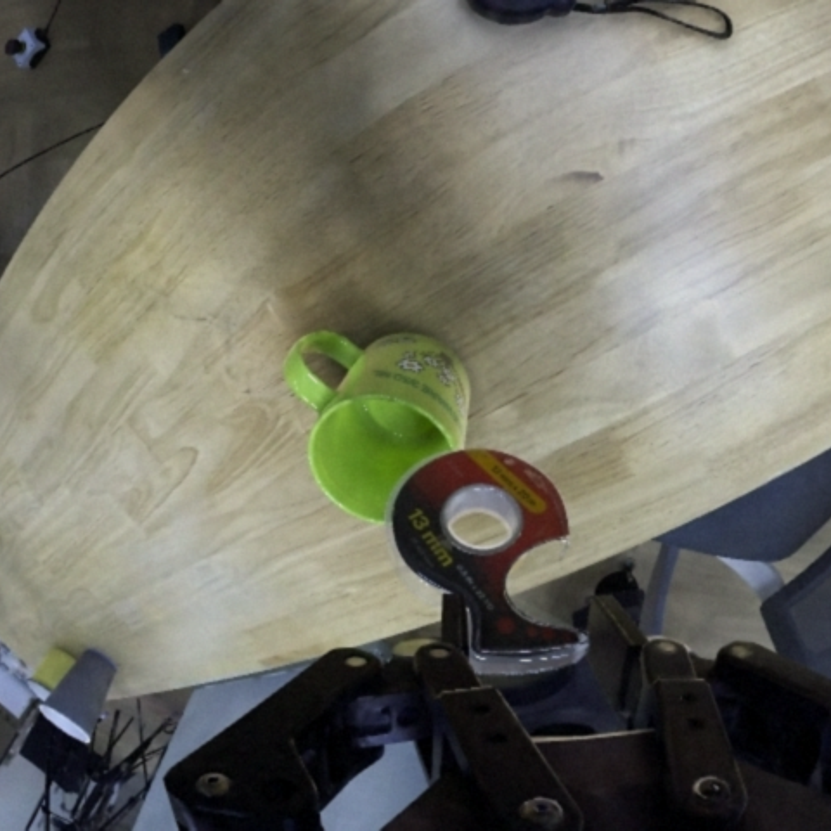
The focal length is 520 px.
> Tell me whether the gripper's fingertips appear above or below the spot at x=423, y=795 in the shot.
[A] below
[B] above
B
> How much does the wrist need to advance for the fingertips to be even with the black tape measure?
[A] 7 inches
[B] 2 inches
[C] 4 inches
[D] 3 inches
D
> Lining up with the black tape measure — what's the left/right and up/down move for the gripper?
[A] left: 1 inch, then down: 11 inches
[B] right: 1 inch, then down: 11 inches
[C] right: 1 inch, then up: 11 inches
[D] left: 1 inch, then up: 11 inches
C
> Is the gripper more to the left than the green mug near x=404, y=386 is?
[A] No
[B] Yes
A
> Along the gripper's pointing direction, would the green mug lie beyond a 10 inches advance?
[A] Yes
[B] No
B
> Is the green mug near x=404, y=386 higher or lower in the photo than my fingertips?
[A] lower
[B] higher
B
